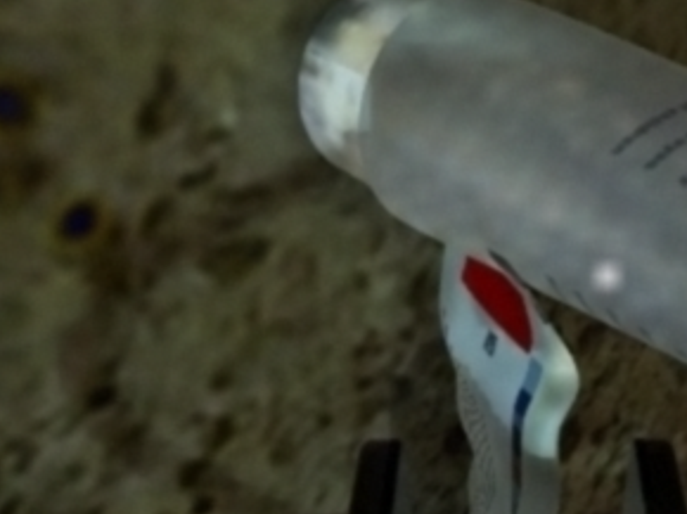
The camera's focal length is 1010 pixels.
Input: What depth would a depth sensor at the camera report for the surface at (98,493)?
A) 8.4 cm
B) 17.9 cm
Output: B)
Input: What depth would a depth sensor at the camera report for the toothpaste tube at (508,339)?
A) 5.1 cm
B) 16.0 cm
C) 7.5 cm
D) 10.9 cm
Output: B)
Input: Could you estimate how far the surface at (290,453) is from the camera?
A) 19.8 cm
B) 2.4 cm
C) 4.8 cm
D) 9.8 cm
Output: A)
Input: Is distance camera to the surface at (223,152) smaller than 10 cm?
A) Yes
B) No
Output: B)
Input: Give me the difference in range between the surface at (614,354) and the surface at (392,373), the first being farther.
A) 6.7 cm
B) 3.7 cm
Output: B)
